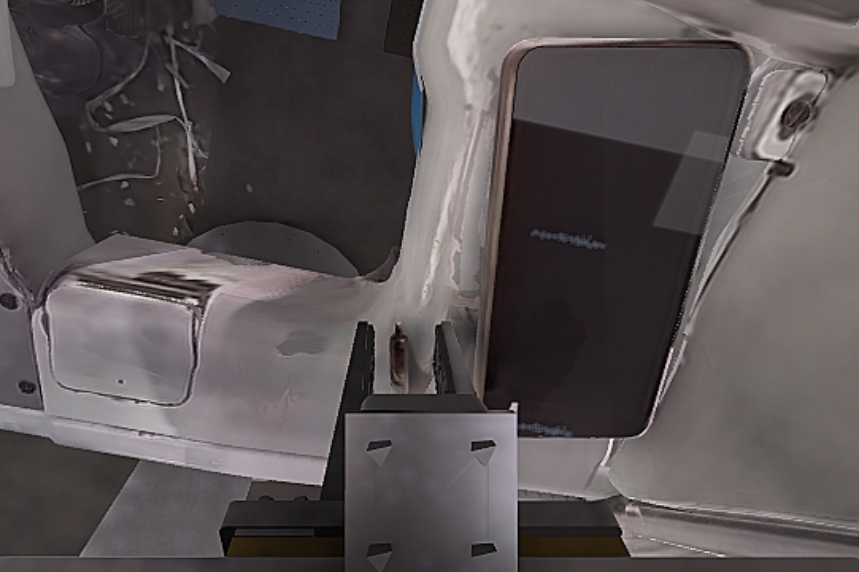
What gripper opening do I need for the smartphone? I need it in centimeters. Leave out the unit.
8.2
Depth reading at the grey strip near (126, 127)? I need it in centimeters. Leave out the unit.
93.1
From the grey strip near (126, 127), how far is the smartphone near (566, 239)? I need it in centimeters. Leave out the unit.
101.5
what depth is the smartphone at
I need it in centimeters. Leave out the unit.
16.7
